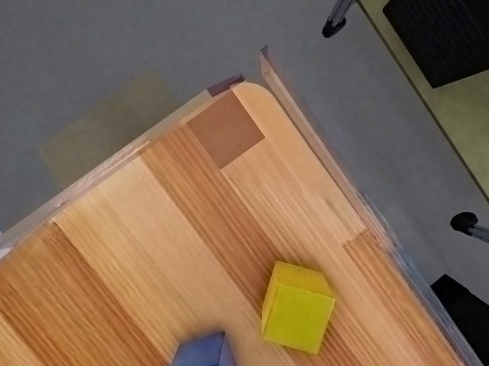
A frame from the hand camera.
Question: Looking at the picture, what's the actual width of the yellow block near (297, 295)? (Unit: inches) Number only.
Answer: 1.4

